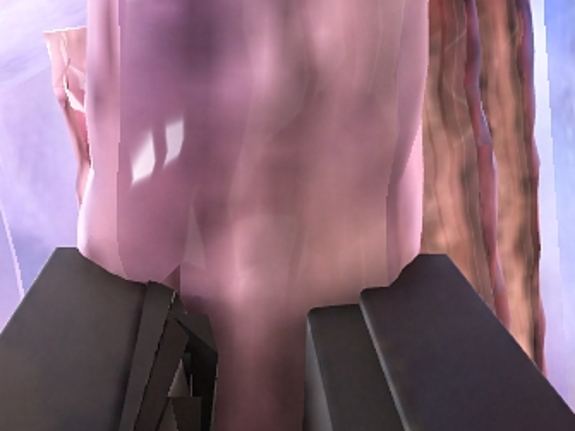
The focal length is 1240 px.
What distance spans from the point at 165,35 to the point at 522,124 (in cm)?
11.2

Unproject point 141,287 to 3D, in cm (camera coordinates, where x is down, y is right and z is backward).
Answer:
(0.4, -0.8, -6.9)

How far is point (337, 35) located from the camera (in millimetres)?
65

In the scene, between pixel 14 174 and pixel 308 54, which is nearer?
pixel 308 54

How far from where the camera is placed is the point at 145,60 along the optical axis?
0.07 m

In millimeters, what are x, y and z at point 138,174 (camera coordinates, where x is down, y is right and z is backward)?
(-2, -8, -68)

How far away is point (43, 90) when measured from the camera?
0.18 m

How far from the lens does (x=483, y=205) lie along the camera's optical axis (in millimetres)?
154

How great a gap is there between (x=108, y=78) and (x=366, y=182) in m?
0.01

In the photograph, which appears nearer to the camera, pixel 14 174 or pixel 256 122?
pixel 256 122

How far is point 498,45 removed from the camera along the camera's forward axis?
6.59 inches

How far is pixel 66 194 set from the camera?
0.18 meters

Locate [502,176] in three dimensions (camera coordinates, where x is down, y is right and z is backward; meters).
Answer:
(-0.005, 0.029, -0.170)

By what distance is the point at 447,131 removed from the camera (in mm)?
150

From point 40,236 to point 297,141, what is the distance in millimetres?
119

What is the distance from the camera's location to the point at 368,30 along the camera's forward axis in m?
0.07

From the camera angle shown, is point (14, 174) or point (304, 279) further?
point (14, 174)

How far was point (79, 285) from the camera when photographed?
0.227ft
